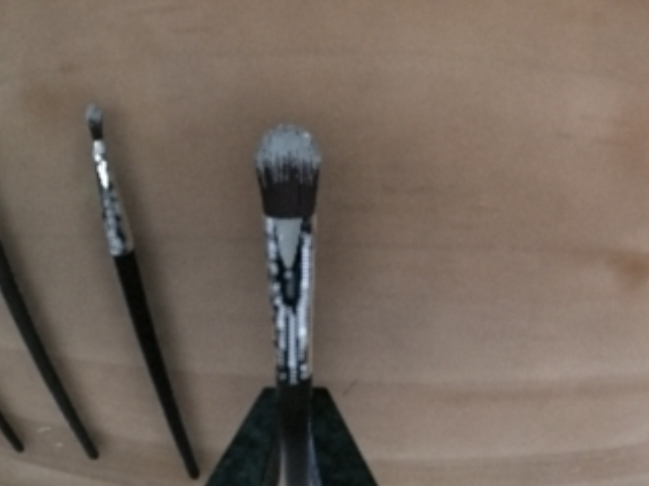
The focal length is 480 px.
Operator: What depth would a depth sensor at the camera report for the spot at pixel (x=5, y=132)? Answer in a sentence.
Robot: It's 98 mm away.
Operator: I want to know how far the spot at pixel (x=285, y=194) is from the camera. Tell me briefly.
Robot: Somewhere near 73 mm.
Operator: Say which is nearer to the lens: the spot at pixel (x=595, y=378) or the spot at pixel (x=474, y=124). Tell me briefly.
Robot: Closer: the spot at pixel (x=474, y=124)
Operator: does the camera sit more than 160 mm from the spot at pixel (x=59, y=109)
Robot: No.
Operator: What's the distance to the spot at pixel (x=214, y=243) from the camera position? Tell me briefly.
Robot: Roughly 113 mm from the viewpoint.
